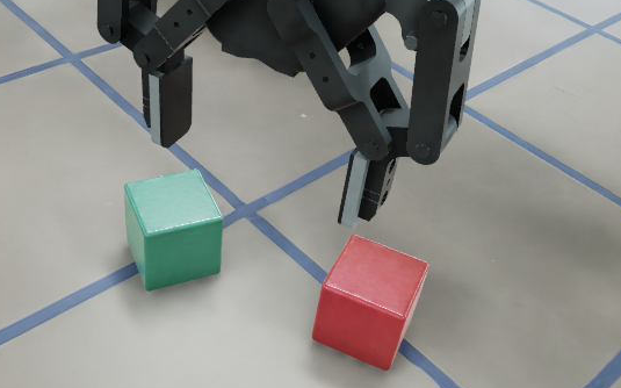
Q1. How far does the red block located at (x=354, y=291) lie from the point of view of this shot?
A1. 391 millimetres

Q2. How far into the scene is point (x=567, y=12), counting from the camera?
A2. 806 millimetres

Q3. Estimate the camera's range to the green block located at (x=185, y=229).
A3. 414 millimetres

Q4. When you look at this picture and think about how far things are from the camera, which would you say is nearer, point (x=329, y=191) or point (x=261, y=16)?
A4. point (x=261, y=16)

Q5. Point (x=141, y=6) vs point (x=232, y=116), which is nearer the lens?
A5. point (x=141, y=6)

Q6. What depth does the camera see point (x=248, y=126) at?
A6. 580 millimetres

